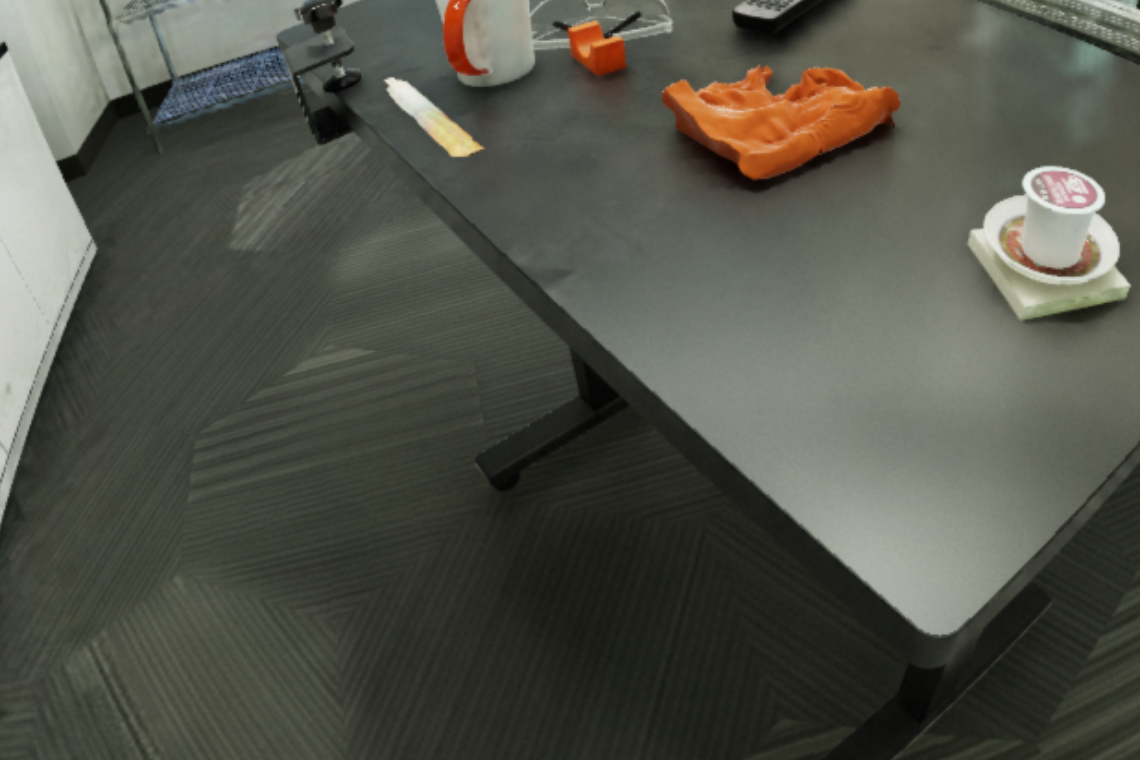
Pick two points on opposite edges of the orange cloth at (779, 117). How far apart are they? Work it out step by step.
True size ≈ 15.8 cm
Edges: (692, 136), (896, 93)
Size in the image = sqrt((896 - 692)^2 + (136 - 93)^2) = 208 px
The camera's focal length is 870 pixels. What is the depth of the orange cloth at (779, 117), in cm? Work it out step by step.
Depth = focal length * true size / size in the image = 870 * 15.8 / 208 = 66.1 cm
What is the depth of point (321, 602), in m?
1.288
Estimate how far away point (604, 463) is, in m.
1.485
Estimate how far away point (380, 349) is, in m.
1.752
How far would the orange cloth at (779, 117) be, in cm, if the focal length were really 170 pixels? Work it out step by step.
Depth = focal length * true size / size in the image = 170 * 15.8 / 208 = 12.9 cm
